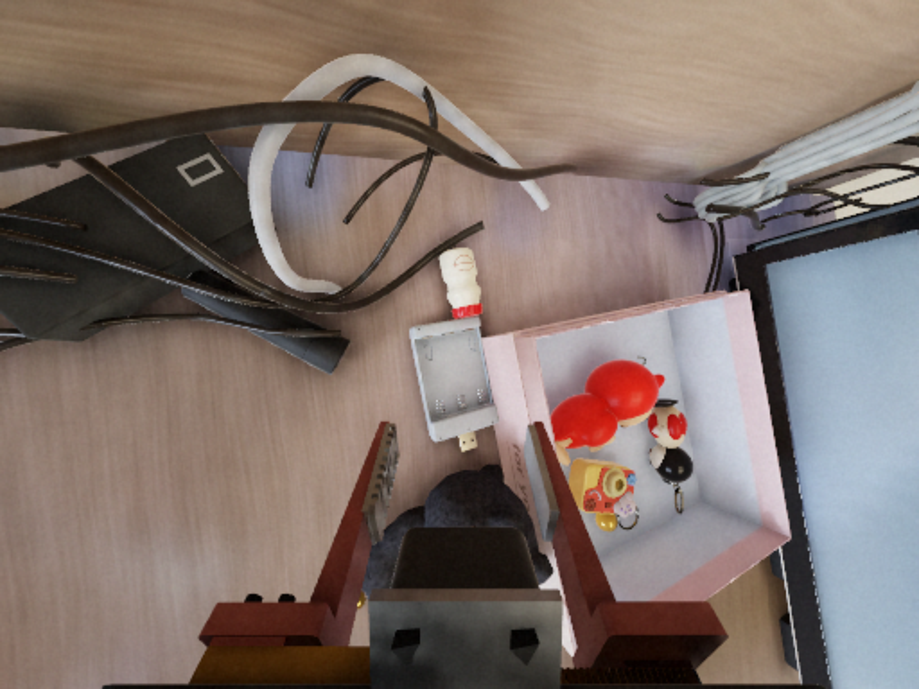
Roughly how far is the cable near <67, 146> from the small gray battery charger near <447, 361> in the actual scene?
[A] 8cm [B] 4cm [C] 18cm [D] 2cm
[C] 18cm

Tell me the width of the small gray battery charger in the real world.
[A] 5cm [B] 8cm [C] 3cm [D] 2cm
[A] 5cm

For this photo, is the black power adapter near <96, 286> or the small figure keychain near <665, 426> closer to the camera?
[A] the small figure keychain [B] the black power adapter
[B] the black power adapter

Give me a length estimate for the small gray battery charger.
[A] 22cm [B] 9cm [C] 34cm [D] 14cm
[B] 9cm

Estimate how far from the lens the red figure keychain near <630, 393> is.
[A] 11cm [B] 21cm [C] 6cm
[B] 21cm

